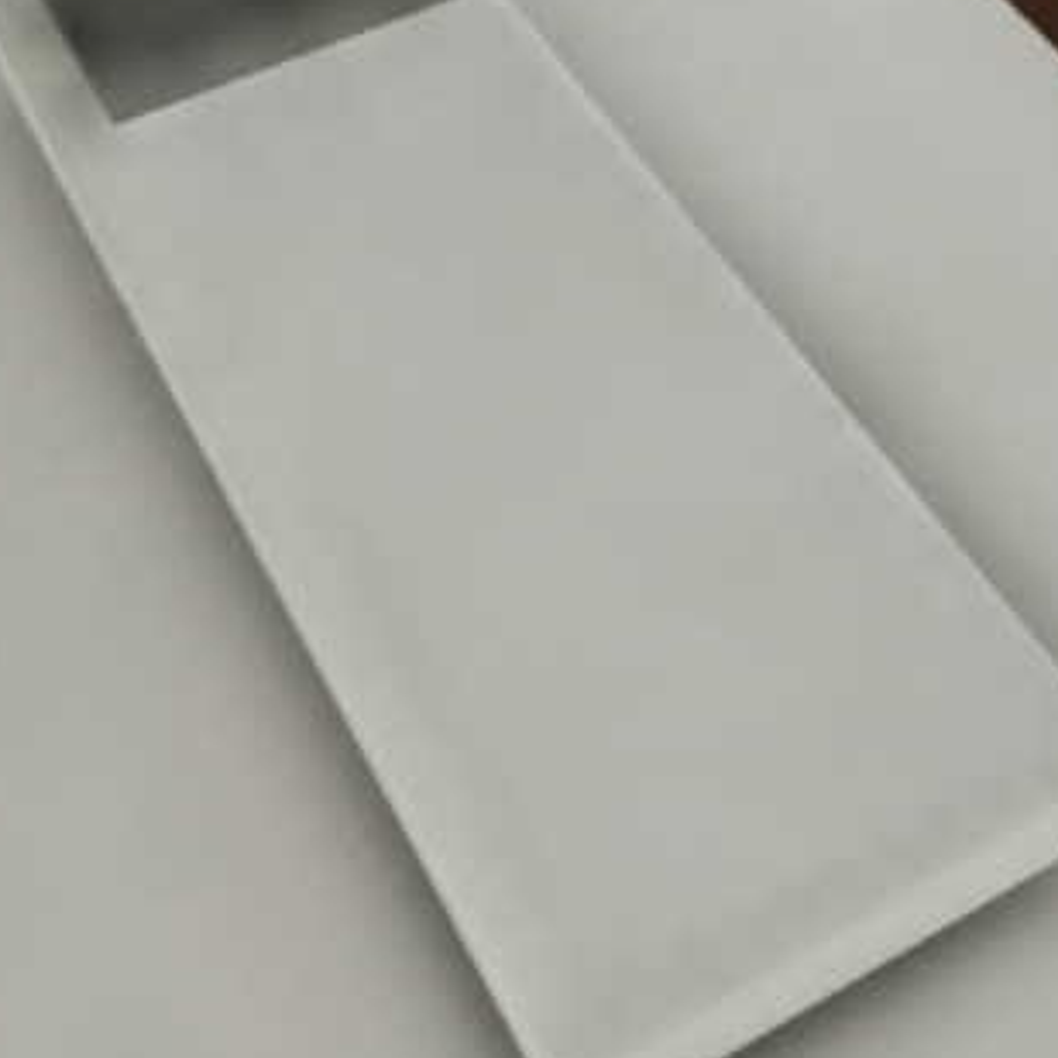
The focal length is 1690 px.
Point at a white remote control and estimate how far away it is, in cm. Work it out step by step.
Position in the image: (369, 297)
Edge pixels: (255, 549), (745, 288)
Size in the image = √((745 - 255)² + (549 - 288)²) = 555 px
Real size ≈ 4.1 cm
Distance = focal length · real size / size in the image = 1690 · 4.1 / 555 = 12.5 cm
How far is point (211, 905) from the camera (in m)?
0.120
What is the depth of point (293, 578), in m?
0.116
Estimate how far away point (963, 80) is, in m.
0.167
